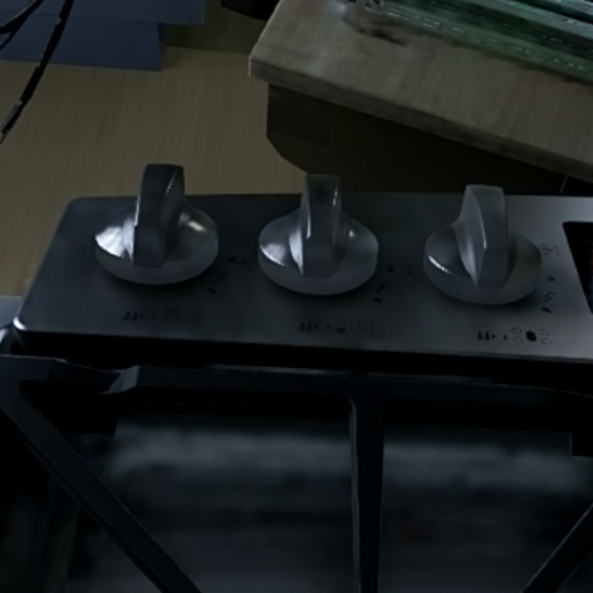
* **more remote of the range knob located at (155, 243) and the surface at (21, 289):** The surface at (21, 289).
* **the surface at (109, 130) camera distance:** 1.78 metres.
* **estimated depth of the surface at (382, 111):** 0.79 metres.
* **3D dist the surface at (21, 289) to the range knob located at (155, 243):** 1.18 metres.
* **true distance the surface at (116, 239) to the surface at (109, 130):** 1.35 metres.
